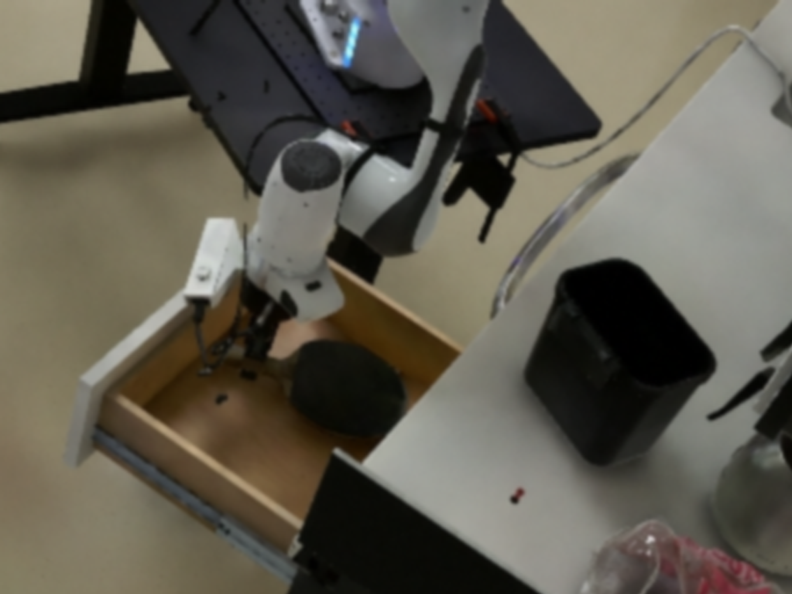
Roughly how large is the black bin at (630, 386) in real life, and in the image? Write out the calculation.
True size ≈ 20.3 cm
Edge pixels: (555, 294), (666, 427)
Apparent size = √((666 − 555)² + (427 − 294)²) = 173 px
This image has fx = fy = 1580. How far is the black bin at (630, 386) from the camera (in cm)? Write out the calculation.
Depth = focal length × true size / apparent size = 1580 × 20.3 / 173 = 185.4 cm
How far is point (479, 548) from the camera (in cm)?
153.9
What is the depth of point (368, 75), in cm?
229.2
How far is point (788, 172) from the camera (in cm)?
234.9
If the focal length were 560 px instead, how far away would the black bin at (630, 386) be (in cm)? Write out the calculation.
Depth = focal length × true size / apparent size = 560 × 20.3 / 173 = 65.7 cm
